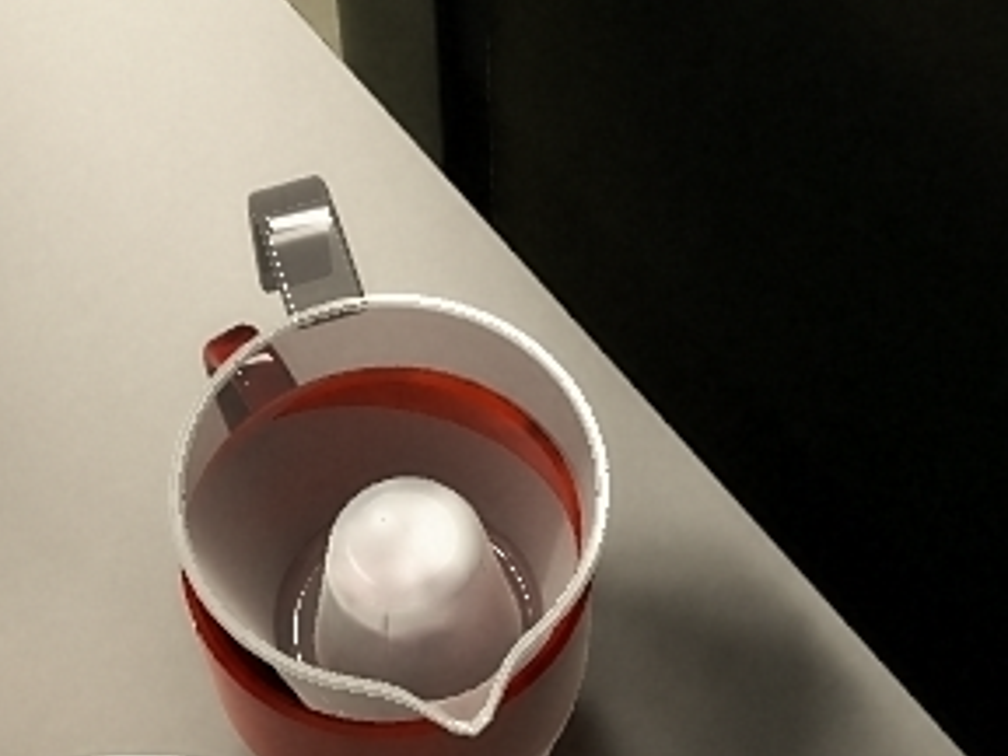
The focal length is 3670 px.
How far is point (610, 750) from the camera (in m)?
0.802
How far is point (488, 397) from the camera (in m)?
0.748
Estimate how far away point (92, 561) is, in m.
0.817
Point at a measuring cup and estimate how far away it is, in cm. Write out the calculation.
Pixel: (250, 495)
Opposite edges: (217, 368), (555, 625)
Size in pixels = sqrt((555 - 217)^2 + (625 - 368)^2) = 425 px
Actual size ≈ 8.7 cm
Distance = focal length * actual size / size in pixels = 3670 * 8.7 / 425 = 75.1 cm
